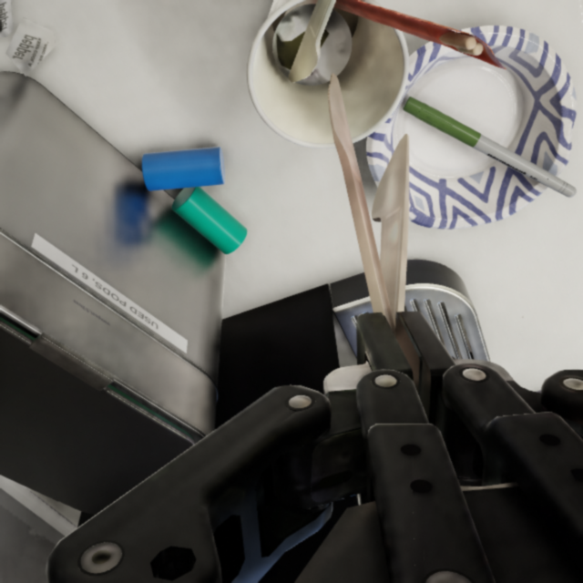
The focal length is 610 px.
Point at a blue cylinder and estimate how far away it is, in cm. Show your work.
Pixel: (177, 171)
Endpoints: (142, 172), (224, 165)
Span in the image = √((224 - 142)² + (172 - 165)²) = 82 px
Physical span ≈ 6.4 cm
Distance = focal length · physical span / span in the image = 610 · 6.4 / 82 = 47.6 cm
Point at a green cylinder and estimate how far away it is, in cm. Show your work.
Pixel: (195, 202)
Endpoints: (179, 192), (241, 244)
Span in the image = √((241 - 179)² + (244 - 192)²) = 81 px
Physical span ≈ 6.6 cm
Distance = focal length · physical span / span in the image = 610 · 6.6 / 81 = 49.7 cm
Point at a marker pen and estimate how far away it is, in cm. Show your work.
Pixel: (529, 169)
Endpoints: (477, 141), (574, 195)
Span in the image = √((574 - 477)² + (195 - 141)²) = 111 px
Physical span ≈ 8.5 cm
Distance = focal length · physical span / span in the image = 610 · 8.5 / 111 = 46.7 cm
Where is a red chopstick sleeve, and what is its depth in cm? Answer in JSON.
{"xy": [466, 40], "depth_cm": 21.9}
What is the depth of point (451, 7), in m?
0.43
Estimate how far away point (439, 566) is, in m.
0.07
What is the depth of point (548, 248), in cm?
56.5
